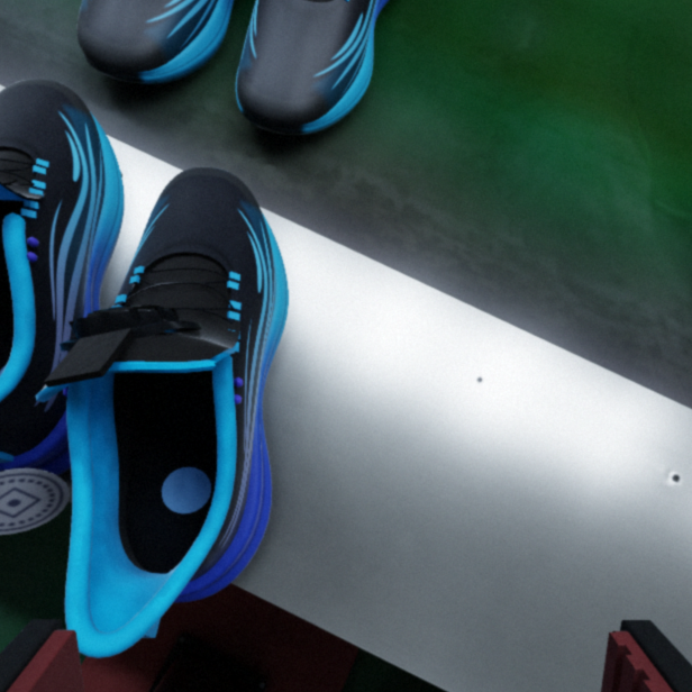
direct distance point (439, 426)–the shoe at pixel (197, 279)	7.2 in
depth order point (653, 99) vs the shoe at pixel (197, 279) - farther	Point (653, 99)
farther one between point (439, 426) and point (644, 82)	Point (644, 82)
